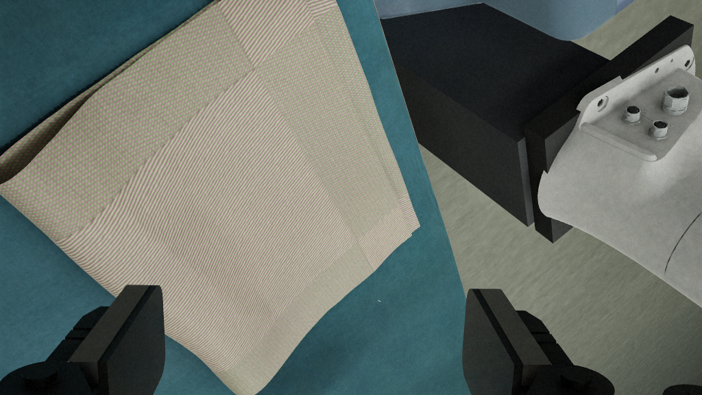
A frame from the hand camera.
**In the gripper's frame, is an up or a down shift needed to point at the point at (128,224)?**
down

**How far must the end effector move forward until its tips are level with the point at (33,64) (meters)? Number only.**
0.221

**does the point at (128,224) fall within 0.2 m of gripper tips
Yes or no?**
no

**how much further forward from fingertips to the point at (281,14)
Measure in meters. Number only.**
0.289

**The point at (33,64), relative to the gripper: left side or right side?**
left

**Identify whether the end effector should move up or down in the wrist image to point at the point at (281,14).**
up

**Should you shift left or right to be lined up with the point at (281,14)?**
left

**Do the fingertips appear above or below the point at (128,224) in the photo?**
below

